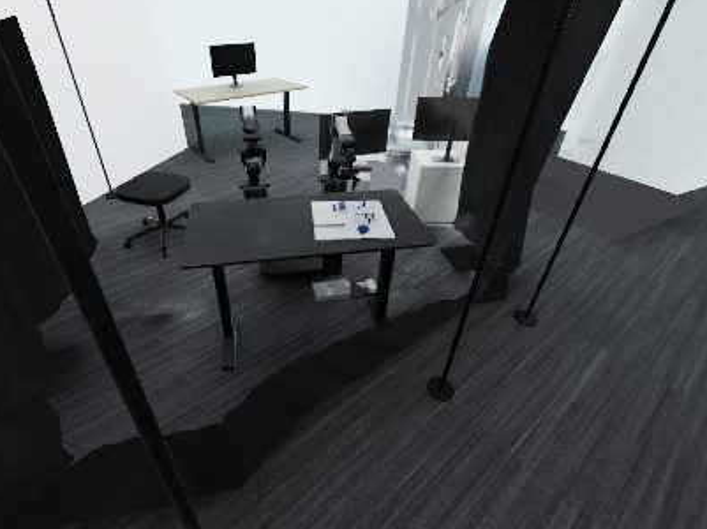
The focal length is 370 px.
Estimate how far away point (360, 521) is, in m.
1.46
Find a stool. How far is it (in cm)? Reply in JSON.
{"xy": [171, 186], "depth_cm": 286.1}
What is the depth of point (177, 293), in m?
2.55
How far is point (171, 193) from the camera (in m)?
2.76
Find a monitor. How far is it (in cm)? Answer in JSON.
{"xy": [450, 124], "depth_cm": 294.9}
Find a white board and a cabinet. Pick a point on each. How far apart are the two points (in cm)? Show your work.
White board: at (327, 219), depth ≈ 188.3 cm
Cabinet: at (416, 187), depth ≈ 316.4 cm
Difference in the image plane ≈ 89.4 cm
Depth difference = 316.4 - 188.3 = 128.1 cm
Distance = sqrt(difference in the image plane^2 + depth difference^2) = sqrt(89.4^2 + 128.1^2) = 156.2 cm
